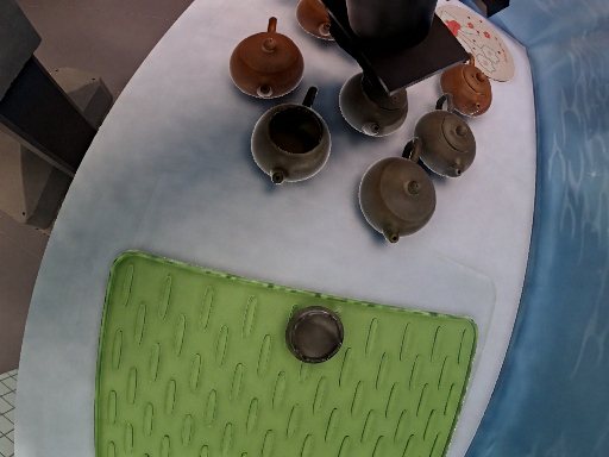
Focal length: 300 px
Question: What's the 3D distance the dark brown teapot lid @ (406, 194) to the red brown teapot lid @ (477, 77)?
A: 0.211 m B: 0.352 m C: 0.127 m D: 0.585 m
Answer: A

Question: So which is further, the surface at (126, 265) or the red brown teapot lid @ (477, 77)?
A: the surface at (126, 265) B: the red brown teapot lid @ (477, 77)
Answer: B

Question: Need depth of the dark brown teapot lid @ (406, 194) from the camera.
A: 0.557 m B: 0.260 m
Answer: B

Question: is the surface at (52, 25) closer than 0.4 m to the camera
A: No B: Yes
Answer: A

Question: Is it the surface at (558, 226) or the surface at (606, 221) that's farther from the camera?
A: the surface at (606, 221) B: the surface at (558, 226)
Answer: B

Question: Tell me how far into the scene the surface at (209, 390) sits, measured from the camera.
A: 0.506 m B: 0.245 m
Answer: B

